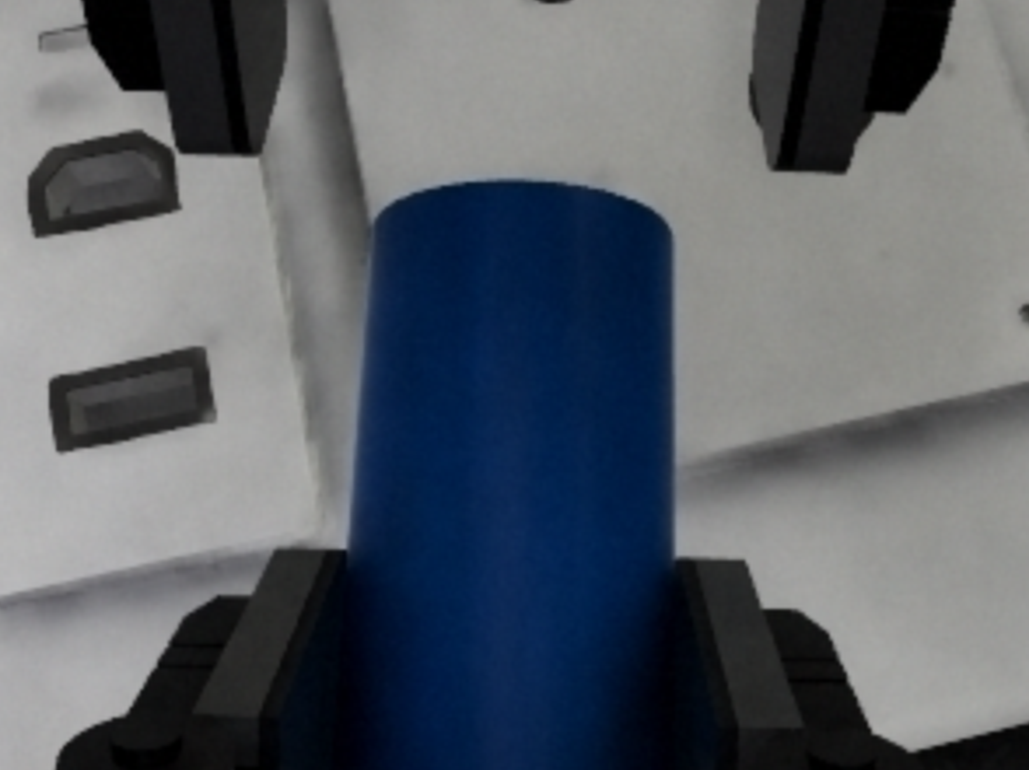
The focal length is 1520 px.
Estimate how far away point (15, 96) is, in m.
0.252
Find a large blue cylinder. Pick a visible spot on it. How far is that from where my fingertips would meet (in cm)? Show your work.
Where the fingertips would meet: at (507, 673), depth: about 14.6 cm
Large blue cylinder: at (463, 369), depth: about 14.5 cm
Ahead = object depth - fingertip depth = 14.5 - 14.6 = -0.1 cm
Right of the fingertips: about -0.4 cm
Down from the fingertips: about -3.0 cm
Distance = sqrt(ahead^2 + right^2 + down^2) = sqrt((-0.1)^2 + (-0.4)^2 + (-3.0)^2) = 3.0 cm
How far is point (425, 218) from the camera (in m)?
0.153
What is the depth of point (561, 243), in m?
0.150
